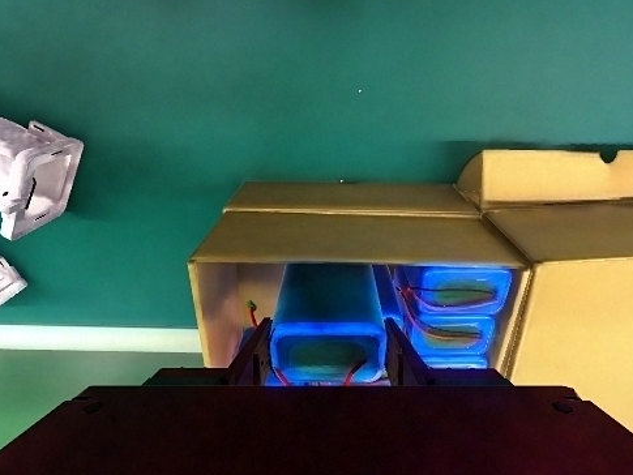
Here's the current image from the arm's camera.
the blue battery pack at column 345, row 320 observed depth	6 inches
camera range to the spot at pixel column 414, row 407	3 inches
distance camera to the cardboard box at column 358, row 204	11 inches
